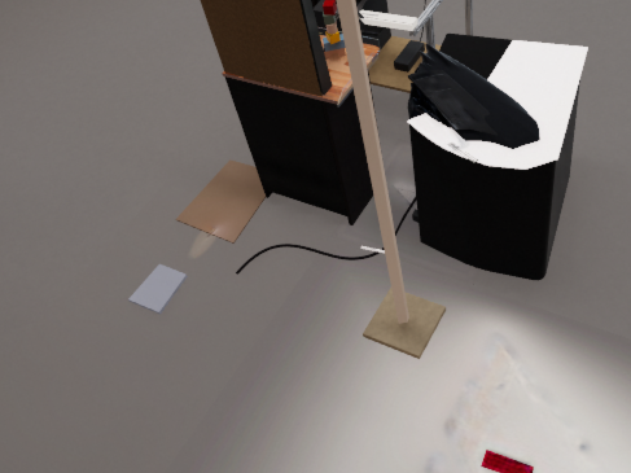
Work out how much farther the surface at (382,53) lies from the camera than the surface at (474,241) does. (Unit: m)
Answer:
0.58 m
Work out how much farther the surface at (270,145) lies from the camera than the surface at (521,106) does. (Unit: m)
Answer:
0.42 m
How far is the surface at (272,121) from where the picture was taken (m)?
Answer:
2.17 m
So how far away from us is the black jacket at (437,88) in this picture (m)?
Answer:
1.91 m
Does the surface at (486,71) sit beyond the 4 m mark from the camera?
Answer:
no
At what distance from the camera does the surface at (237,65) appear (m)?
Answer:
2.06 m
